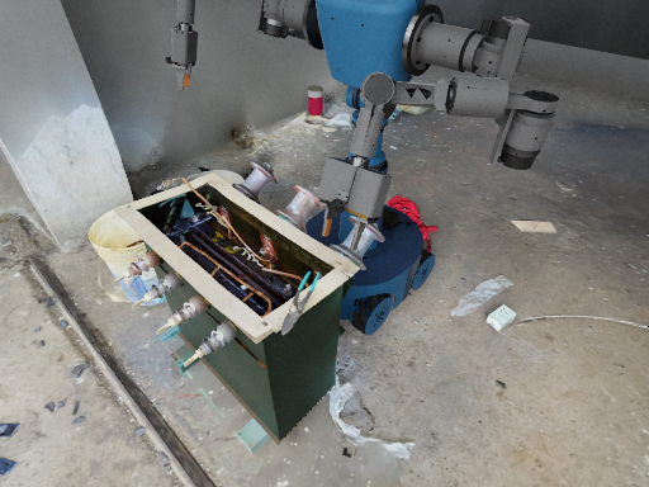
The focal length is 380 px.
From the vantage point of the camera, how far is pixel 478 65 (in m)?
0.890

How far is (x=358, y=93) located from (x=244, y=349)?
2.825 ft

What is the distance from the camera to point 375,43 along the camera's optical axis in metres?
0.997

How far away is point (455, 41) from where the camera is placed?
0.900 metres

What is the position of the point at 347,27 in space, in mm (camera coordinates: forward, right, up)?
(1018, 63, 579)

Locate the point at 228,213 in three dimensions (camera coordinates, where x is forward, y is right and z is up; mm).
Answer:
(1300, -328, 102)

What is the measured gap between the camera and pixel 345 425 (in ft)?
4.294

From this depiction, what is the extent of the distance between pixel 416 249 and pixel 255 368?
88.4cm

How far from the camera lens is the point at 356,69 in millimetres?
1092

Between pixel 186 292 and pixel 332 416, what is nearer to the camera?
pixel 186 292

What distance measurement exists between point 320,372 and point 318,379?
0.133 ft

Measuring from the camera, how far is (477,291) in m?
1.780

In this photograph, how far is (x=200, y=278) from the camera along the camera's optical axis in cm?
91.9

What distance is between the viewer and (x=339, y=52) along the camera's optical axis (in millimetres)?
1099

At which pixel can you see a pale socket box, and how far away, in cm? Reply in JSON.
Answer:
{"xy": [501, 316], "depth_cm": 161.6}

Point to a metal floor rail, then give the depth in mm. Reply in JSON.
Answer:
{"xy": [169, 438], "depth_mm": 1289}

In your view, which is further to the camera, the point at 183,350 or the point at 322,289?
the point at 183,350

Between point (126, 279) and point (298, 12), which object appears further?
point (126, 279)

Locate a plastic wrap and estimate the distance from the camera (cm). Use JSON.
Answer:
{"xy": [336, 402], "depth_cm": 136.4}

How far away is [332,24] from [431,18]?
272 mm
